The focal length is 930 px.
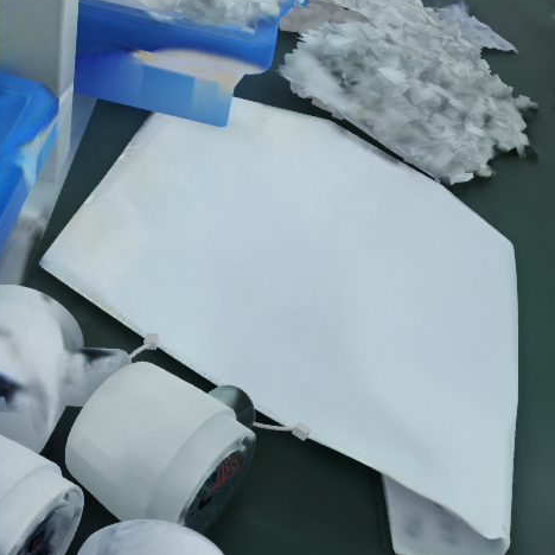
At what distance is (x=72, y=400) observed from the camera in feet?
1.22

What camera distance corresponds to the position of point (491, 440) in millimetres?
435

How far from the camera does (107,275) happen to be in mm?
476

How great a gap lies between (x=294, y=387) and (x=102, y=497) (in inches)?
4.76

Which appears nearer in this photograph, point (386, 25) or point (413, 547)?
point (413, 547)

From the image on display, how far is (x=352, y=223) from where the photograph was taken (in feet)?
1.81

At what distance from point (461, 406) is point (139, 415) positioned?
0.573ft

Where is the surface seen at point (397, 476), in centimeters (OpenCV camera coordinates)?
(5.2, 8.6, 40.5)

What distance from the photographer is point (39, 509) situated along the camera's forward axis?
12.12 inches

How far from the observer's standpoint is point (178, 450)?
1.109 ft

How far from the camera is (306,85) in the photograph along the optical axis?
2.101 ft

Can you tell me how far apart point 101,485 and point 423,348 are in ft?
0.65

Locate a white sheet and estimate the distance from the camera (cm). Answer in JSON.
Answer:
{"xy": [265, 288], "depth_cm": 49.2}

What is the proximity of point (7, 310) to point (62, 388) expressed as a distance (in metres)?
0.04

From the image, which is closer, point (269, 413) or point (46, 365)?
point (46, 365)

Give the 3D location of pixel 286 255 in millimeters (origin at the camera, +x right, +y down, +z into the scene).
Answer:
(5, -12, 517)

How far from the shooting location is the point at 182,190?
0.55 metres

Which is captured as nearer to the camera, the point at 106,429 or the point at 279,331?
the point at 106,429
